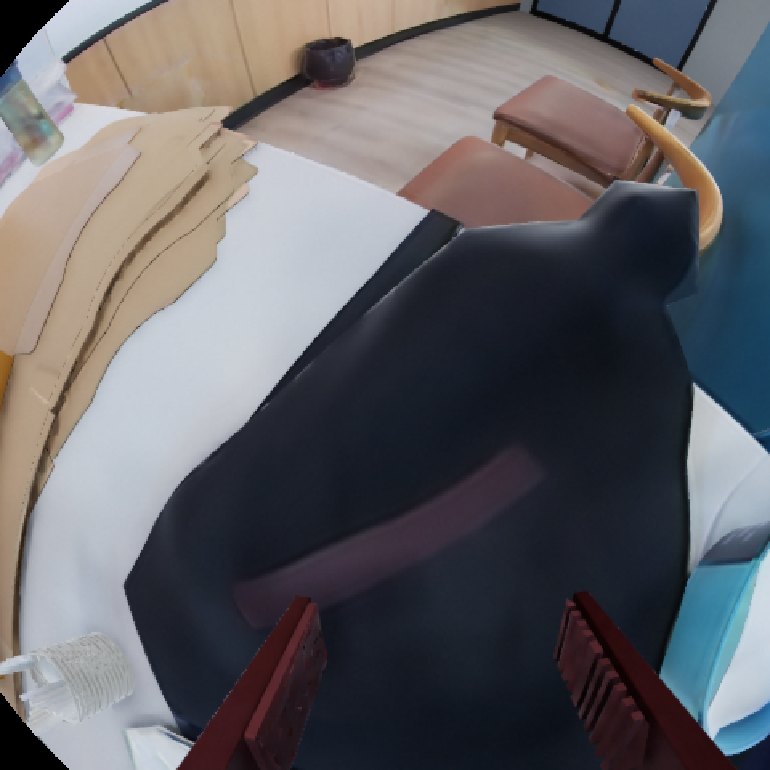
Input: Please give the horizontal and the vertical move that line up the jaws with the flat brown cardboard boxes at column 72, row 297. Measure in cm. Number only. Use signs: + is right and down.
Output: -26.4, -12.3
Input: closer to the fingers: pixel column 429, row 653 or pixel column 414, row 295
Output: pixel column 429, row 653
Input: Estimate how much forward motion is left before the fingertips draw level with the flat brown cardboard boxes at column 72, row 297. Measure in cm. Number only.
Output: 9.9
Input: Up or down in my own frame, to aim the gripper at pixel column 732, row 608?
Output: down
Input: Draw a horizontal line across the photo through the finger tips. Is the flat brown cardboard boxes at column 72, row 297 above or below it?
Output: above
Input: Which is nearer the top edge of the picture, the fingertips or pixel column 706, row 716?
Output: the fingertips
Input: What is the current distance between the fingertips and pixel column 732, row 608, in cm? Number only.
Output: 13.6
